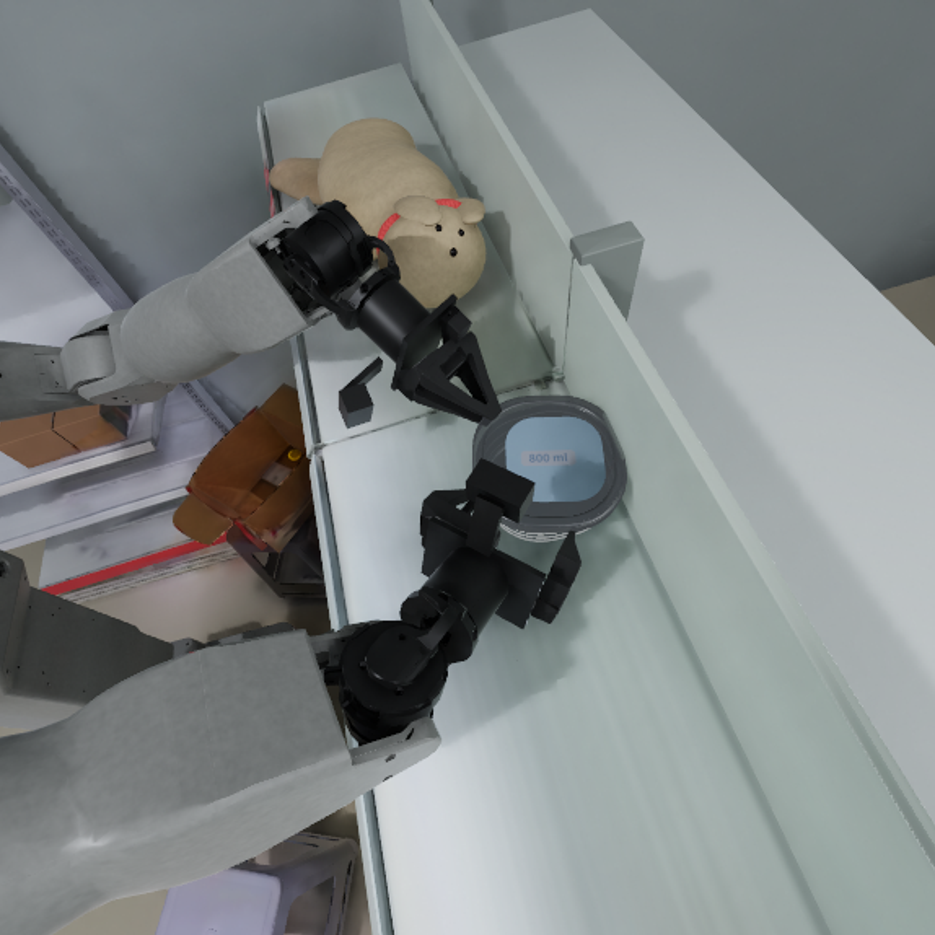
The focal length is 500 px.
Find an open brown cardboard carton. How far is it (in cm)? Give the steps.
Location: (232, 487)
Edge pixels: (216, 443), (307, 516)
Apparent span = √((307 - 216)² + (516 - 443)²) = 117 px
Real span ≈ 34.3 cm
Depth = focal length × real span / apparent span = 500 × 34.3 / 117 = 146.6 cm
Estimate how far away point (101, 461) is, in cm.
144.6
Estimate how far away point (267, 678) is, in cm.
27.3
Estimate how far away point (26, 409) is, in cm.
68.4
